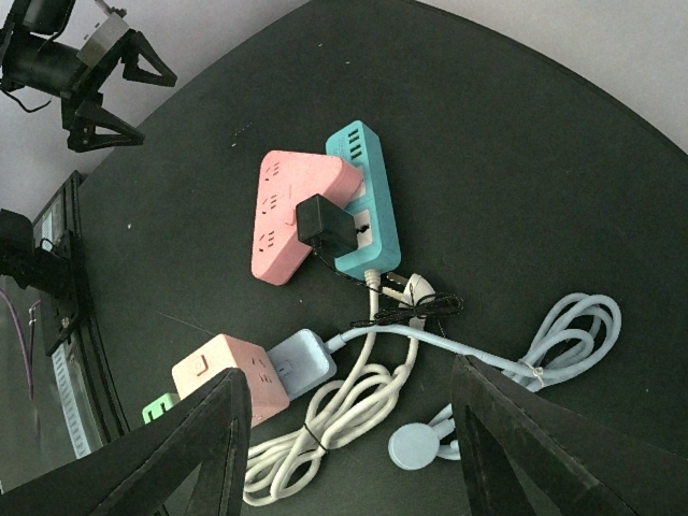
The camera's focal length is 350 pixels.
(1) Say the depth of the black plug at [315, 232]. [inches]
Solution: 10.3 inches.
(2) What's the camera's distance to the teal power strip at [356, 153] in inches?
Solution: 13.1 inches.
(3) I'd like the distance from the camera to the light blue power strip at [313, 360]. [inches]
Solution: 10.9 inches.
